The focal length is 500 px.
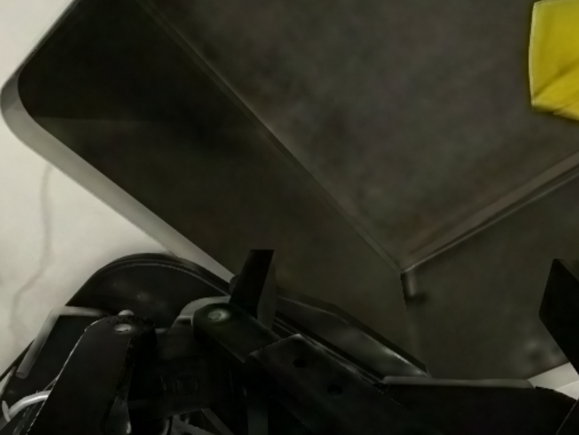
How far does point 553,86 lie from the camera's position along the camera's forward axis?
0.461m

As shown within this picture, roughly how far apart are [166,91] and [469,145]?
0.963ft

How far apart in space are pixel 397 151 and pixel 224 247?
24.2cm

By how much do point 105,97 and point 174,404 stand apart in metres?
0.277

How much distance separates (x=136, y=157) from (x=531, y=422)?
0.297 metres

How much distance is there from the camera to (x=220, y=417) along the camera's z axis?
0.109 m

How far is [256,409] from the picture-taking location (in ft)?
0.302

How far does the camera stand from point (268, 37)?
0.461 m

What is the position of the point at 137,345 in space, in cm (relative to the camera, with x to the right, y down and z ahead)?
(-3.1, 2.7, 10.3)

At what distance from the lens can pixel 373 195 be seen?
549 millimetres

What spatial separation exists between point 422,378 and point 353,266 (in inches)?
16.70

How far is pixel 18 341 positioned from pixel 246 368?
32.8 cm

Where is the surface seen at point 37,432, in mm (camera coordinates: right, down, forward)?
(-39, 34, 77)

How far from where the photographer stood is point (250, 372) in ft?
0.299

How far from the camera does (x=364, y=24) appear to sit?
450mm

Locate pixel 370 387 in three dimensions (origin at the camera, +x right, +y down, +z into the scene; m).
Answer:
(0.014, 0.029, 0.080)

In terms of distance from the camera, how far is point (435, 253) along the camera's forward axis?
59.1 centimetres

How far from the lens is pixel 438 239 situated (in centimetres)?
58.0
